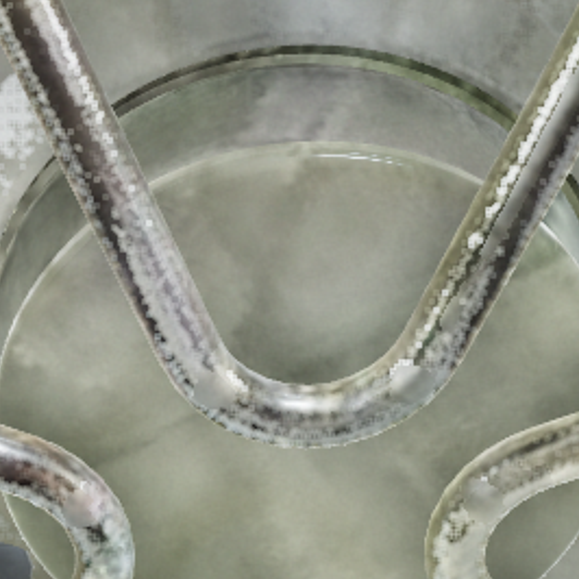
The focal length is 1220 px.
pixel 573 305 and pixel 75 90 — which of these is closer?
pixel 75 90

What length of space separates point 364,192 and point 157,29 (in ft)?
0.13

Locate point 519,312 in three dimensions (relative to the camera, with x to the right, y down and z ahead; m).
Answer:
(0.030, 0.003, 0.161)

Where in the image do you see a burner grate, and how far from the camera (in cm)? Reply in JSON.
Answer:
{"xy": [551, 142], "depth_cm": 12.2}

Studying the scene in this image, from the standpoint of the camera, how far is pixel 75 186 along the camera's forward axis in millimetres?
122

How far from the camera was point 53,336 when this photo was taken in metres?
0.16

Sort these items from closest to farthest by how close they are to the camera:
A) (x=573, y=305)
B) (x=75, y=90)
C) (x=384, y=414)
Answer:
(x=75, y=90), (x=384, y=414), (x=573, y=305)

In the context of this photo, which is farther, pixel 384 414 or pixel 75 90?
pixel 384 414

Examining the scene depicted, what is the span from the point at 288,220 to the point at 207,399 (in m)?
0.03

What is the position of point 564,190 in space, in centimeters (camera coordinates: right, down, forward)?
(4.0, -1.4, 18.1)

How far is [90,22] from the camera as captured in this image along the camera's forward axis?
0.548 ft

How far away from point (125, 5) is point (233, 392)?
0.203ft

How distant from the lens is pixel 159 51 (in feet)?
0.54

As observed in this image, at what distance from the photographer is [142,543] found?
0.569ft

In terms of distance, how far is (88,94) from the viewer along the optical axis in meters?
0.12

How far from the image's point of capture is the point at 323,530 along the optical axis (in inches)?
6.85

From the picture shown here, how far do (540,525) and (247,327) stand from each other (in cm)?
5.4

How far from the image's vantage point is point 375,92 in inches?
6.52
